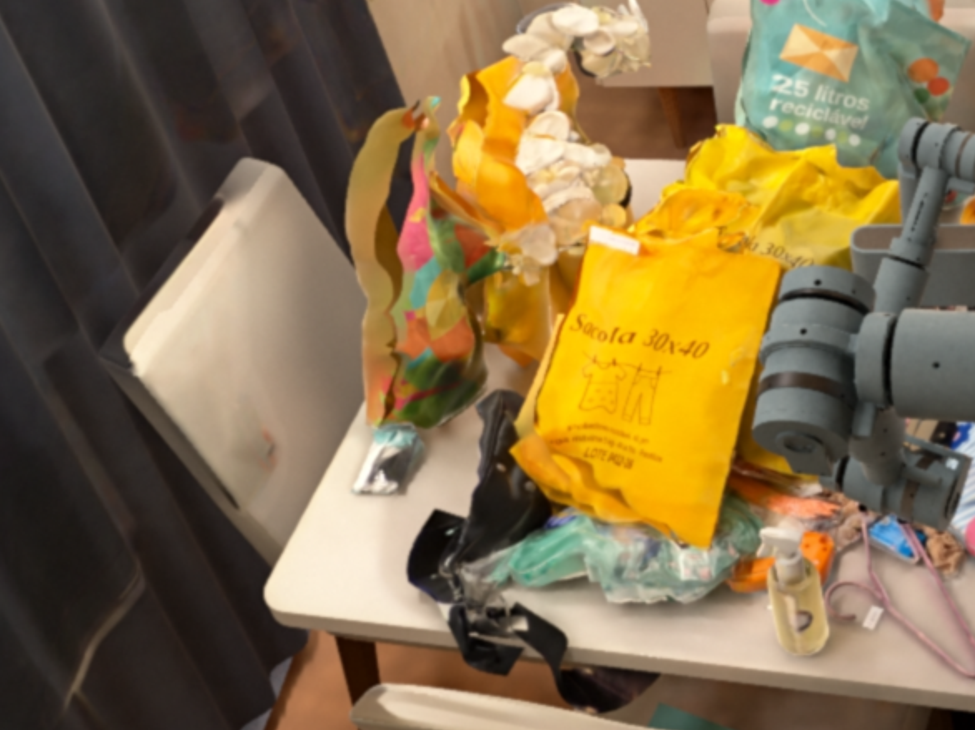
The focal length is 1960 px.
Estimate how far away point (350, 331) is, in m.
2.963
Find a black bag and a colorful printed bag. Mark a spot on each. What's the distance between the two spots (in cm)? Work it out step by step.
Black bag: at (506, 512), depth ≈ 235.0 cm
Colorful printed bag: at (426, 286), depth ≈ 244.5 cm
Difference in the image plane ≈ 29.0 cm
Depth difference = 244.5 - 235.0 = 9.5 cm
Straight-line distance = sqrt(difference in the image plane^2 + depth difference^2) = sqrt(29.0^2 + 9.5^2) = 30.5 cm
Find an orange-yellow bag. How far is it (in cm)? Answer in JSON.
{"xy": [499, 182], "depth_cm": 243.4}
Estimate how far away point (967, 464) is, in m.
2.005
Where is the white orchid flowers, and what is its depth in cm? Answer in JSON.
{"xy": [583, 203], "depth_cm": 245.8}
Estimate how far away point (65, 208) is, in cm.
271.2
